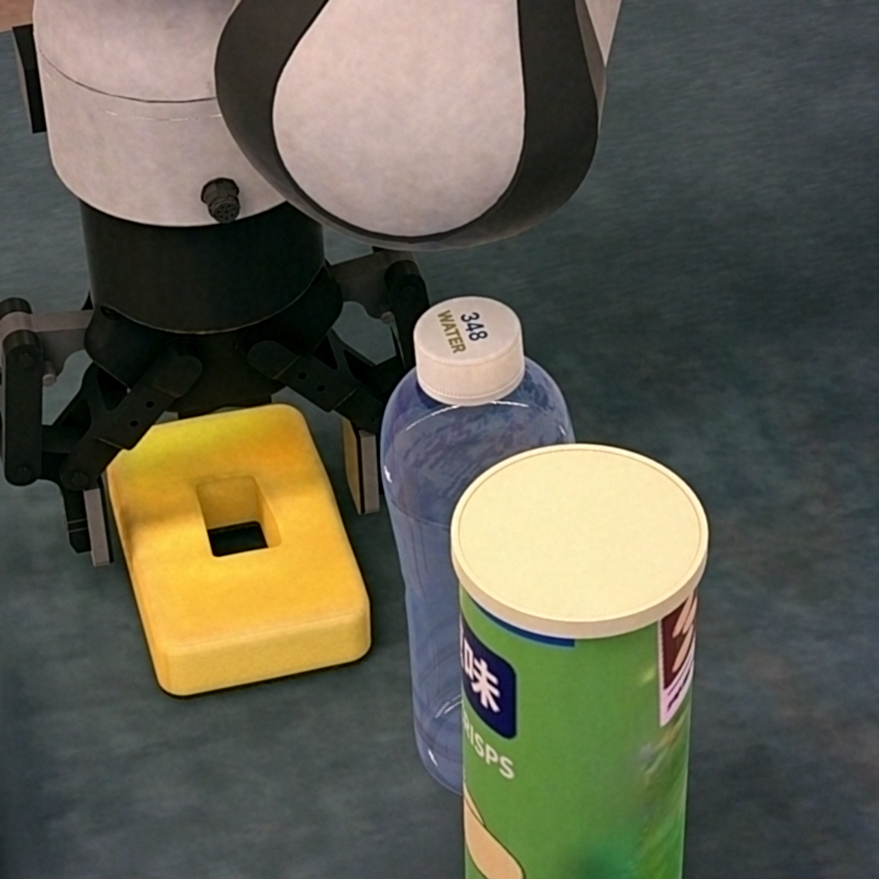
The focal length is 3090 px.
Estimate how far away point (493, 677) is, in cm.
83.4
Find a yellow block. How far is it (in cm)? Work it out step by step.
Location: (297, 603)
Edges: (130, 577), (341, 522)
Apparent span = √((341 - 130)² + (577 - 522)²) = 218 px
Physical span ≈ 7.4 cm
Distance = focal length × physical span / apparent span = 3090 × 7.4 / 218 = 104.9 cm
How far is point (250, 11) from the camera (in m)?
0.776
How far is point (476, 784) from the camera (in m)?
0.875
